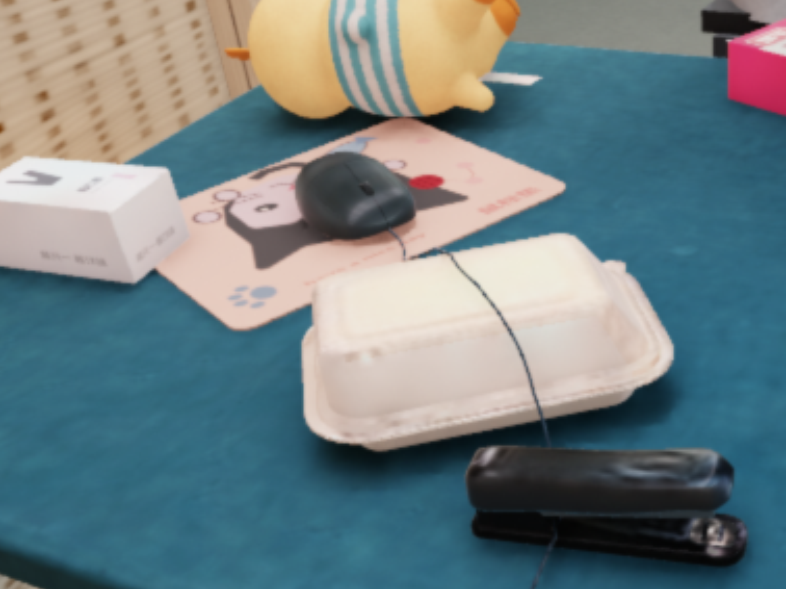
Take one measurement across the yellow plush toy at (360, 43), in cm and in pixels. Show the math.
Real span: about 21.5 cm
Edges: (252, 61), (517, 17)
Span in pixels = sqrt((517 - 252)^2 + (61 - 17)^2) = 269 px
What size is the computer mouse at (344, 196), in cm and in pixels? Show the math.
Real span: about 7.5 cm
Edges: (297, 208), (401, 182)
Span in pixels = sqrt((401 - 297)^2 + (208 - 182)^2) = 107 px
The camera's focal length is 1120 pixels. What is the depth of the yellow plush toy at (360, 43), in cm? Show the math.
Distance = focal length * real span / span in pixels = 1120 * 21.5 / 269 = 89.5 cm
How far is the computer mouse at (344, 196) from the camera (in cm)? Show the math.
Distance = focal length * real span / span in pixels = 1120 * 7.5 / 107 = 78.5 cm
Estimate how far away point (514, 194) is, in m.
0.791
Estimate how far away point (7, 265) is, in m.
0.761
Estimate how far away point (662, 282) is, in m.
0.679
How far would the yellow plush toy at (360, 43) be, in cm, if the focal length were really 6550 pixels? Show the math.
Distance = focal length * real span / span in pixels = 6550 * 21.5 / 269 = 523.5 cm
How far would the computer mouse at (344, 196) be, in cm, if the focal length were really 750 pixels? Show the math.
Distance = focal length * real span / span in pixels = 750 * 7.5 / 107 = 52.6 cm
